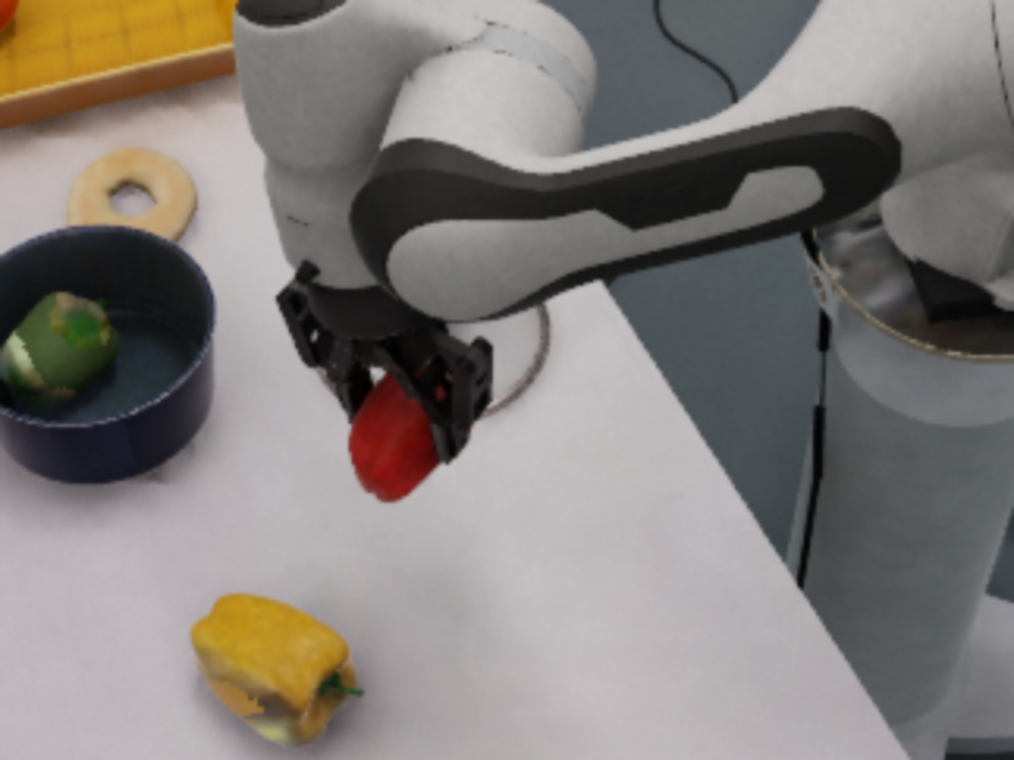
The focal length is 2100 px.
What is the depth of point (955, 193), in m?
1.48
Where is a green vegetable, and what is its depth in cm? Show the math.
Position in the image: (83, 347)
Opposite edges: (15, 392), (106, 301)
Apparent size = sqrt((106 - 15)**2 + (392 - 301)**2) = 129 px
Actual size ~ 9.2 cm
Distance = focal length * actual size / apparent size = 2100 * 9.2 / 129 = 149.8 cm
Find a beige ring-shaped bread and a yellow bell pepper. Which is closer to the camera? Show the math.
Beige ring-shaped bread: pixel (145, 171), depth ~ 157.5 cm
Yellow bell pepper: pixel (309, 667), depth ~ 124.7 cm
Comparison: 124.7 < 157.5
Closer to the camera: yellow bell pepper
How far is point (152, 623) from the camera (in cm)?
134.1
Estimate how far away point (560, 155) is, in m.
1.01
